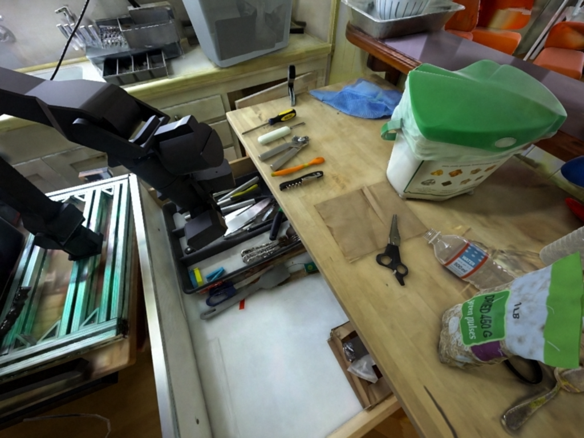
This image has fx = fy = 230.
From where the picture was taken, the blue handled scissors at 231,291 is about 62.2 cm away.
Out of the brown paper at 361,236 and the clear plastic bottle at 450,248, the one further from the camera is the brown paper.
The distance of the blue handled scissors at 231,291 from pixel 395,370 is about 42.0 cm.
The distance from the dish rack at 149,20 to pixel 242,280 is 124.1 cm.
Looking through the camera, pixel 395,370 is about 36.5 cm away.
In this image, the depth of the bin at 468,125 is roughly 38.1 cm.
